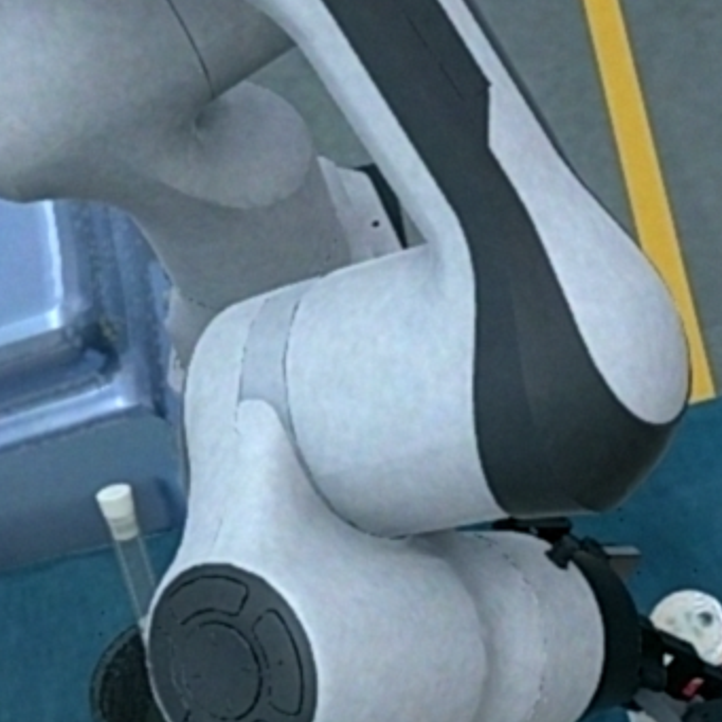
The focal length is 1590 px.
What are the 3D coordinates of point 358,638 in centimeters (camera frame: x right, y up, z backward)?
(-0.1, -8.6, -49.0)

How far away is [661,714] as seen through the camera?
66.0cm

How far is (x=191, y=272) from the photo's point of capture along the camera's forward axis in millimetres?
927

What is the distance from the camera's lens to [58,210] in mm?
1196

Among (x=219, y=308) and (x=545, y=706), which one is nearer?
(x=545, y=706)

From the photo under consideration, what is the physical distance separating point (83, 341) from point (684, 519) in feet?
1.477

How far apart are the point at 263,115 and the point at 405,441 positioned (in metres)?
0.435

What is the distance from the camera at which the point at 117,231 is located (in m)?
1.272

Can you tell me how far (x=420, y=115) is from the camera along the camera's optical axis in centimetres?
46.8

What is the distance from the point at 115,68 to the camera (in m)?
0.770

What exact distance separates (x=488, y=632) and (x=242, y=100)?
0.445 metres

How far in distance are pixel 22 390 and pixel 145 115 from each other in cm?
44.0

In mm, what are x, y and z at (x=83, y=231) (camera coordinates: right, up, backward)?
(-204, 94, -1197)

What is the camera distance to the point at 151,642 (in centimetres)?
51.3

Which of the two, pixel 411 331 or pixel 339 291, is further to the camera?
pixel 339 291

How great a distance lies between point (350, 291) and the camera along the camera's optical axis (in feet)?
1.736

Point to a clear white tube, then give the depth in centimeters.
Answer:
[130,549], 90.1 centimeters
